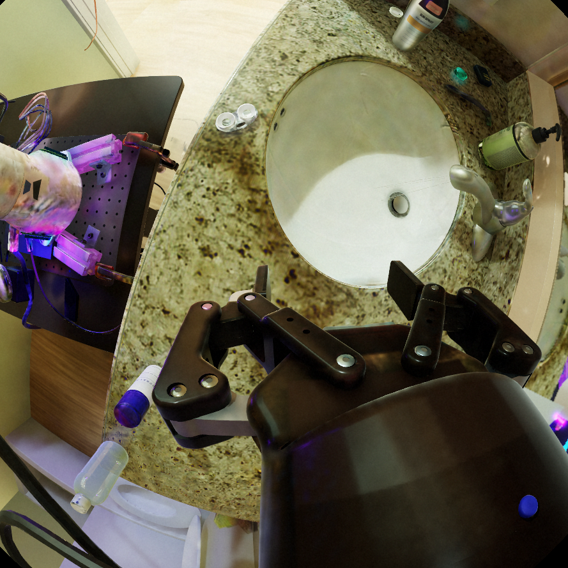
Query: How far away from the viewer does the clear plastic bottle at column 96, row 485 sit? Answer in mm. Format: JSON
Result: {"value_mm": 250}
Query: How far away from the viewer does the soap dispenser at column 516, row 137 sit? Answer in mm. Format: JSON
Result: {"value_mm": 272}
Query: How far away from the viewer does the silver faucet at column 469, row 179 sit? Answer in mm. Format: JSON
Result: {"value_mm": 298}
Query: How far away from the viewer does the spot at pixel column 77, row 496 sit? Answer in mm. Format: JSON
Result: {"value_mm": 217}
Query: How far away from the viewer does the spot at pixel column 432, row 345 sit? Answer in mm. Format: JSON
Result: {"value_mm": 75}
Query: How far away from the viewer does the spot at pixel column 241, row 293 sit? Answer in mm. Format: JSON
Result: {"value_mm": 132}
